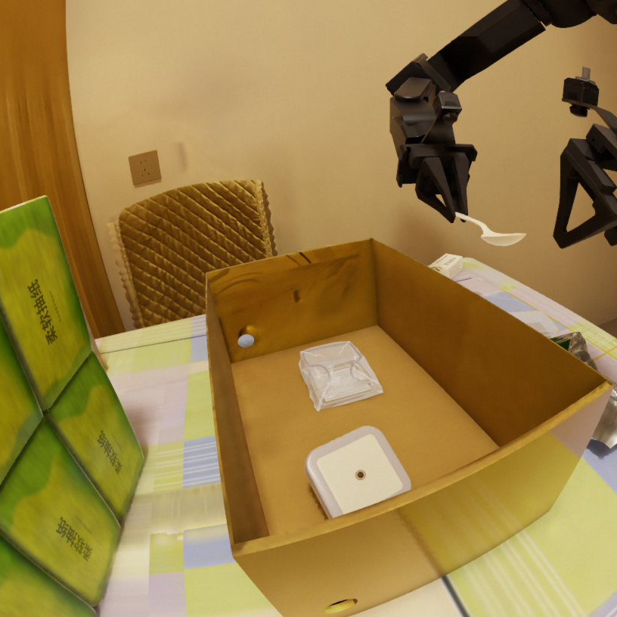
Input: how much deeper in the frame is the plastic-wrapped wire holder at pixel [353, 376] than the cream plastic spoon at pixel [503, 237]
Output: 3.7 in.
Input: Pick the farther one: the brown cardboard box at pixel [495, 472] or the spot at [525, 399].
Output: The spot at [525, 399].
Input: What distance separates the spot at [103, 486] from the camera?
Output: 8.7 in.
